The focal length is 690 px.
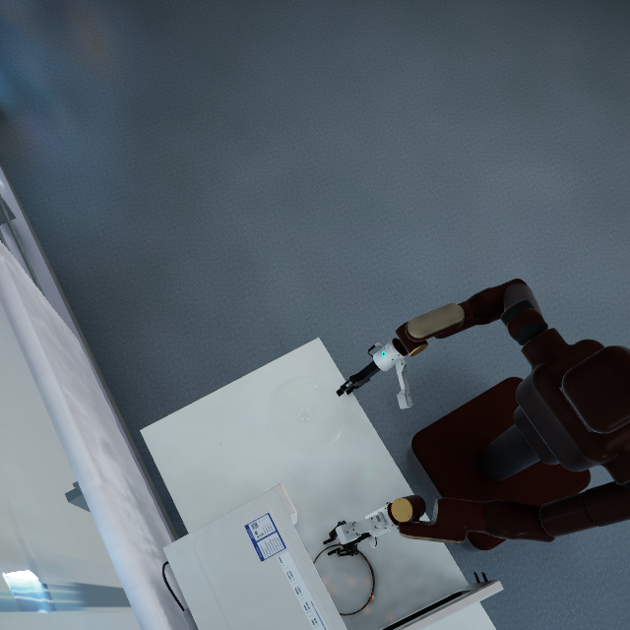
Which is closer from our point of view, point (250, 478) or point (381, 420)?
point (250, 478)

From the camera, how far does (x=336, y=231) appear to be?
10.334 feet

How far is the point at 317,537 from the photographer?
6.248 ft

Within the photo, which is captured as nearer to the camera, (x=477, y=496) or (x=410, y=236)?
(x=477, y=496)

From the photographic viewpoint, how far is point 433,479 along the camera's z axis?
2.479 metres

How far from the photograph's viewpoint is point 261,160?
329.1 centimetres

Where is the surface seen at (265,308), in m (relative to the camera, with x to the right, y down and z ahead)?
(-0.217, -0.028, 2.989)

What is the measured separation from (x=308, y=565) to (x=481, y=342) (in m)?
1.588

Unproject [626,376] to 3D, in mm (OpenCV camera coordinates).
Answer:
(614, 121, 1351)

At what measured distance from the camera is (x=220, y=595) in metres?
1.601

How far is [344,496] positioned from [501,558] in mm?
999

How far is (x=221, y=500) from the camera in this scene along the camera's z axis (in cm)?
193.7

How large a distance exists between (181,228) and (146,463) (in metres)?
1.067

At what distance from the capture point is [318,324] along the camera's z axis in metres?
2.967

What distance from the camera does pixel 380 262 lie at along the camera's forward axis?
3.094 metres

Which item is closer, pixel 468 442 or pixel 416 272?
pixel 468 442

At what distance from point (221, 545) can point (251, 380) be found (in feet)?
1.843
